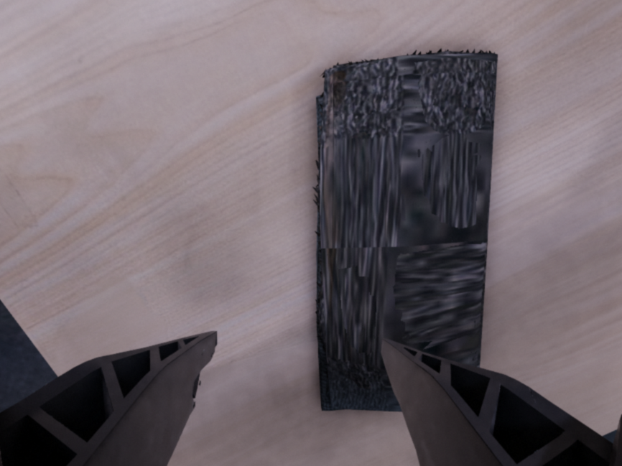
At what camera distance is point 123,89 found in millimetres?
150

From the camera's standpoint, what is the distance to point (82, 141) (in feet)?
0.502

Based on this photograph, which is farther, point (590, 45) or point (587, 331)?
point (587, 331)

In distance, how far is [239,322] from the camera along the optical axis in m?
0.174

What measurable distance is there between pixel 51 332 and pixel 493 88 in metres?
0.221

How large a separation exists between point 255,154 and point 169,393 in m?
0.106

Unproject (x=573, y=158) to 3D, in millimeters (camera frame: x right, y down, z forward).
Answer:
(114, -32, 170)

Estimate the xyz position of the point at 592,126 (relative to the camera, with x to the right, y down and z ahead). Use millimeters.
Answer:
(120, -45, 168)

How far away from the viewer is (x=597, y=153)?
0.171 meters

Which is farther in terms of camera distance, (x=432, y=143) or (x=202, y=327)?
(x=202, y=327)

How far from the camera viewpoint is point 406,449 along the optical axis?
19.5 centimetres

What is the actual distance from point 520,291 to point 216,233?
0.143m

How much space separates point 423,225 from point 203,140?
9.8 cm

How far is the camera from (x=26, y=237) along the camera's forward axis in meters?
0.159

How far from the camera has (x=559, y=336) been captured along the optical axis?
0.188 meters

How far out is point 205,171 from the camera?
159 mm

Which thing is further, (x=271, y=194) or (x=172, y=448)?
(x=271, y=194)
